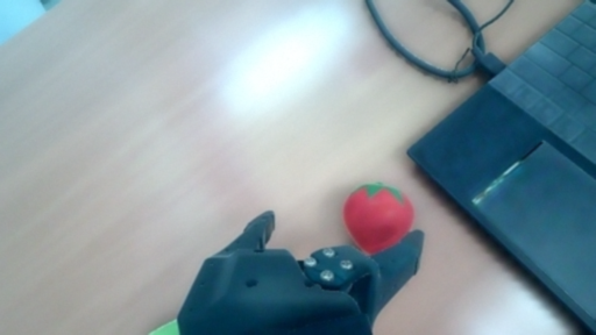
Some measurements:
Identify whether the spot at pixel column 141, row 15 is left or right of the gripper in the image. Format: JSON
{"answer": "left"}
How far does the TCP still need to travel forward to reach the level of the spot at pixel column 506, row 227? Give it in inches. Format: JSON
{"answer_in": 0.3}
Compute the depth of the black cable at column 437, row 71 in camera coordinates. Give it in inches. Format: JSON
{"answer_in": 10.3}
Compute the up-down displacement of the black cable at column 437, row 71 from the gripper's pointing axis in the end effector's frame. Give it in inches. Format: JSON Use signs: + is up.
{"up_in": 3.8}
left/right + up/down from the gripper axis to the spot at pixel column 199, row 91
Give it in inches. Format: JSON Count right and up as positive.
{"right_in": -4.2, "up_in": 3.0}
What's the approach-axis offset to the spot at pixel column 199, row 91 from the fingertips? Give it in inches. Format: JSON
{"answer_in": 5.7}
Is the spot at pixel column 141, row 15 still farther away than 4.4 inches along the line the tool tip is pointing? Format: JSON
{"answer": true}
